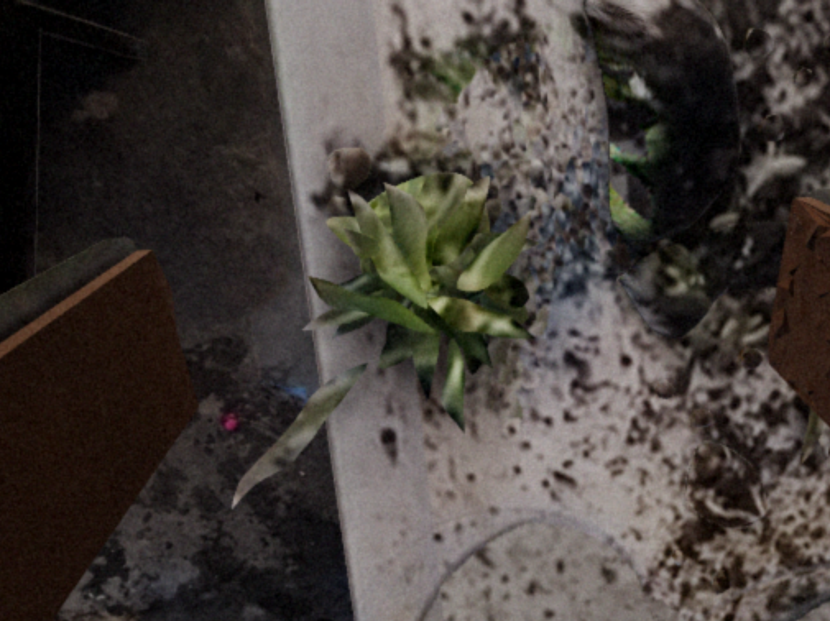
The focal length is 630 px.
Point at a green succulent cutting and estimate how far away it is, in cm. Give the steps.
Location: (451, 253)
Opposite edges: (340, 216), (531, 340)
Size in the image = sqrt((531 - 340)**2 + (340 - 216)**2) = 228 px
Real size ~ 6.3 cm
Distance = focal length * real size / size in the image = 630 * 6.3 / 228 = 17.4 cm
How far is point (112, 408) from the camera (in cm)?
7.0
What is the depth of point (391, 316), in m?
0.16
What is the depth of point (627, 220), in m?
0.19
